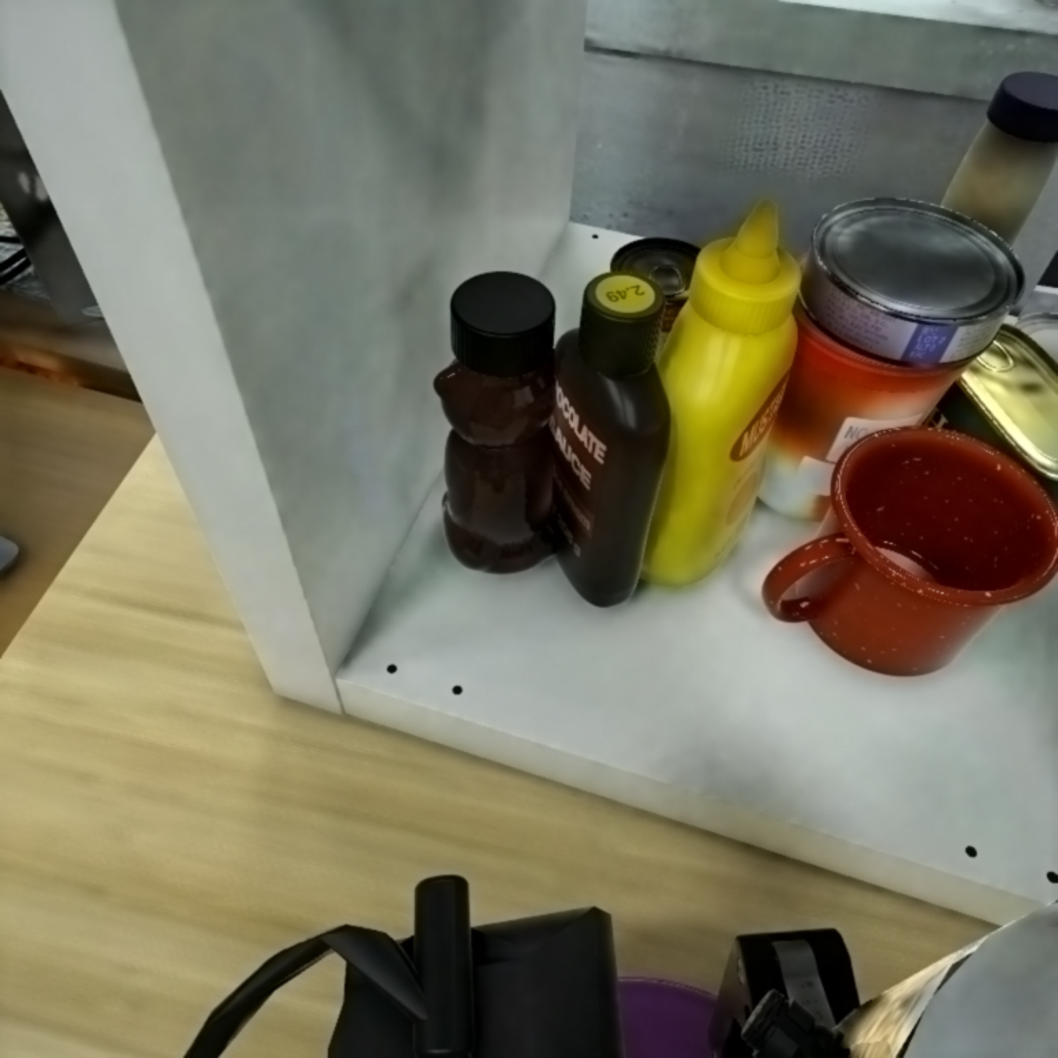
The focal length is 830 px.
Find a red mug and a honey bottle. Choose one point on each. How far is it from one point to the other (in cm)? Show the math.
Red mug: pixel (903, 582), depth: about 32.7 cm
Honey bottle: pixel (503, 316), depth: about 30.7 cm
Difference across the image: about 18.5 cm
Depth difference = 32.7 - 30.7 = 2.0 cm
Total distance = sqrt(difference across the image^2 + depth difference^2) = sqrt(18.5^2 + 2.0^2) = 18.6 cm
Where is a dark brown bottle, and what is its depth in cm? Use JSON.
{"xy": [591, 416], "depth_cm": 31.7}
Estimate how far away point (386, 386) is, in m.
0.344
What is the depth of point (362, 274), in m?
0.294
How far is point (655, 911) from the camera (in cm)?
35.9
